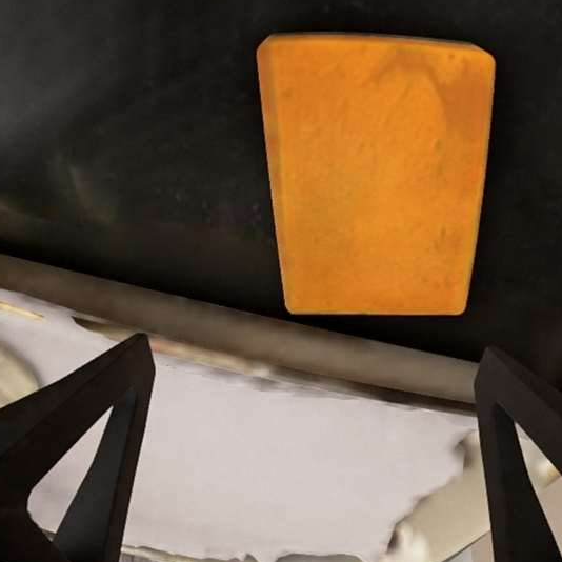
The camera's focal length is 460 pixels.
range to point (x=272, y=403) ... 23 centimeters.
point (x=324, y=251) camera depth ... 16 centimeters.
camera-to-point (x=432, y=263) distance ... 16 centimeters.
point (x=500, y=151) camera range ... 15 centimeters.
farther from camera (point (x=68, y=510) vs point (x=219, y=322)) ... Point (x=219, y=322).
